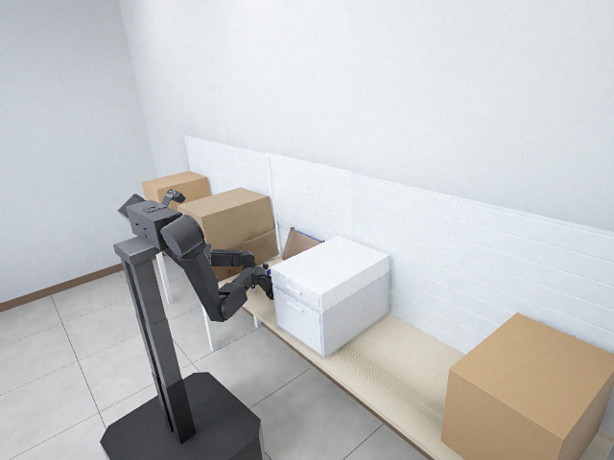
Check whether the distance from the camera to the spot at pixel [210, 260] exceeds 0.9 m. Answer: Yes
Check whether the distance from the camera to the white box @ [357, 318] exceeds 1 m. Answer: Yes
Check whether the distance from the camera to the storage box @ [320, 285] exceeds 2 m. Answer: No
Check whether the distance from the camera to the spot at pixel [351, 272] exceeds 0.8 m. Answer: Yes
Check whether the distance from the camera to the spot at pixel [117, 429] exceeds 3.6 m. Answer: No
